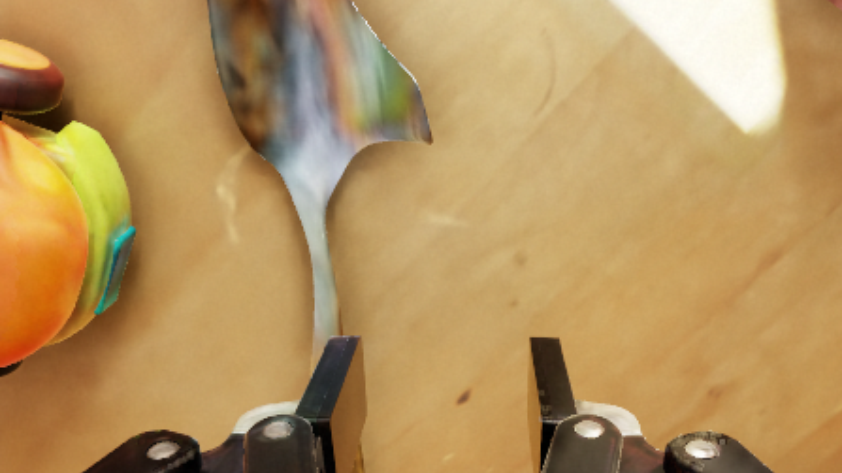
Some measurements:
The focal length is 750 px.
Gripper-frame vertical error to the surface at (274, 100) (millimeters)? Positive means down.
-53

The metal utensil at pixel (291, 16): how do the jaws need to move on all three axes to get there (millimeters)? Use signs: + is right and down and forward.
-43, -76, 62

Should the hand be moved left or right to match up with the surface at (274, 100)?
left

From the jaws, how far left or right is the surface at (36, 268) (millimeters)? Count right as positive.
-103

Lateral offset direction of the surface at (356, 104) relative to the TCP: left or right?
left

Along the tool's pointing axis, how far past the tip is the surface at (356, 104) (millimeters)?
59

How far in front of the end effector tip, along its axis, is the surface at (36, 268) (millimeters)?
20

